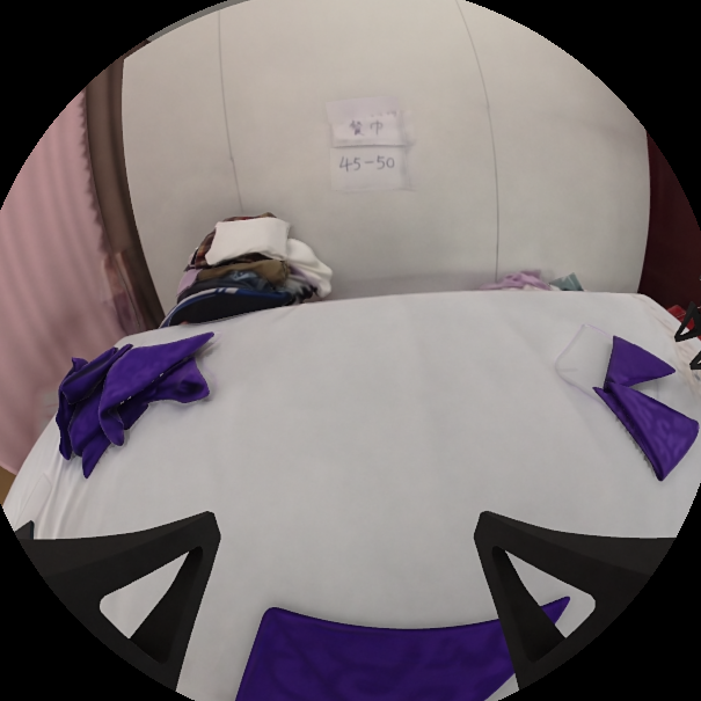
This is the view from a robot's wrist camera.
### The folded purple napkin at (635,371): more than 10 centimeters from the lens or not? Reply YES or NO.
YES.

### How far into the scene is pixel (443,629), counting from the camera?
Looks like 10 centimeters.

### What's the depth of pixel (124,407) in this frame?
Approximately 30 centimeters.

